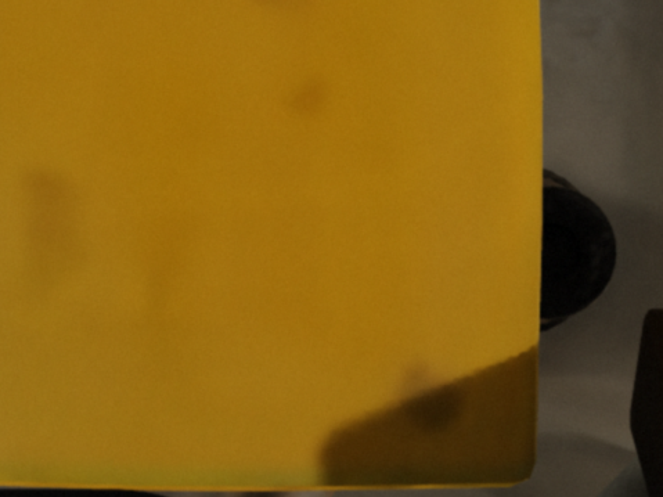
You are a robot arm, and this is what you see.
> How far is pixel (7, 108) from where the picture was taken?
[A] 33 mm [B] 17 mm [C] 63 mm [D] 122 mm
D
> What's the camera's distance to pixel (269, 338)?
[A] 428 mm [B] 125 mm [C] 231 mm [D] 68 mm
B
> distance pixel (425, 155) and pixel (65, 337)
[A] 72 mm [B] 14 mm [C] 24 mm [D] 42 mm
D
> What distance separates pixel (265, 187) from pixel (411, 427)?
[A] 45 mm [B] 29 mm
B
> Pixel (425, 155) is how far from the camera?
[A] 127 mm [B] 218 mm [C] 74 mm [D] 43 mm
A
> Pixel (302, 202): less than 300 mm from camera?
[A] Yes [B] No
A
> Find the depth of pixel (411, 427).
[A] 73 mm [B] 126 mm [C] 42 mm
B
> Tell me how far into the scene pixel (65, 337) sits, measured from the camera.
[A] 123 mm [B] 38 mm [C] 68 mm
A
